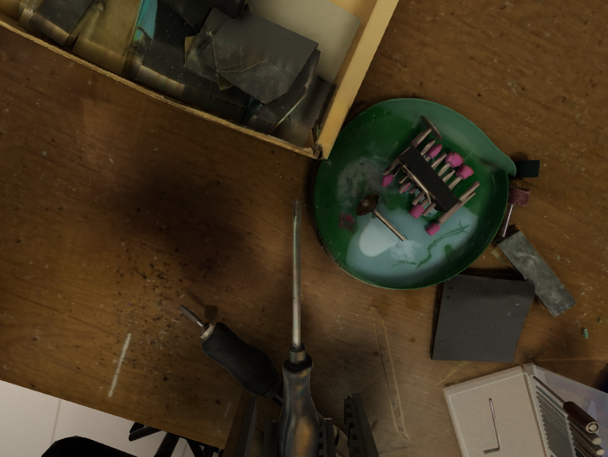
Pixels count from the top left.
| the bit case at (577, 416) up/down offset (gripper frame) | 4.9cm down |
| lateral gap from the fingertips to the bit case at (577, 416) | 17.7cm right |
| left-right and up-down from the gripper axis to the spot at (164, 151) | 9.4cm left; 12.0cm up |
| hand-cam up/down offset from the gripper's centerline to the spot at (261, 303) | 0.8cm up |
| the dark grey square sheet at (492, 324) left/right of gripper | right |
| the spot at (261, 303) offset from gripper (L/R) | 3.0cm left |
| the spot at (164, 151) forward distance from tips along the gripper's pointing direction | 7.4cm |
